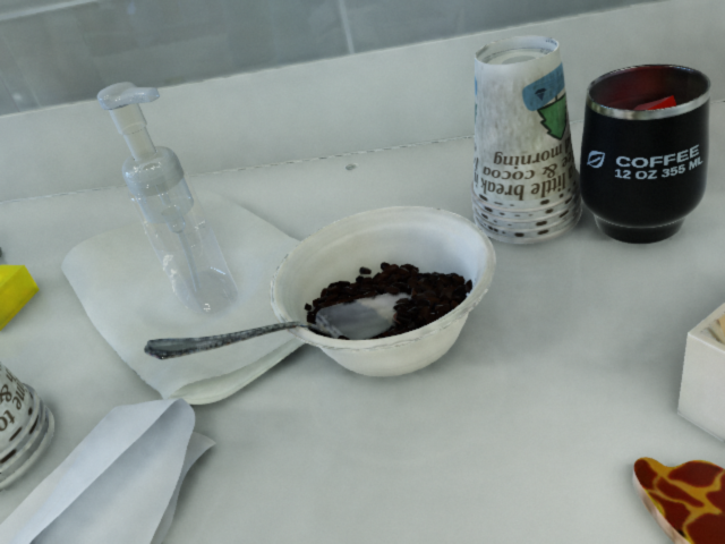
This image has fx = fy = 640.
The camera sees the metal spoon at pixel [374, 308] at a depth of 455 mm.
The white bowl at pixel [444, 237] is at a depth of 476 mm.
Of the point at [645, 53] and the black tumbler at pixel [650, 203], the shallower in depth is the black tumbler at pixel [650, 203].
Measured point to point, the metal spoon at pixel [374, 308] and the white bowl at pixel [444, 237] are 77 mm apart.
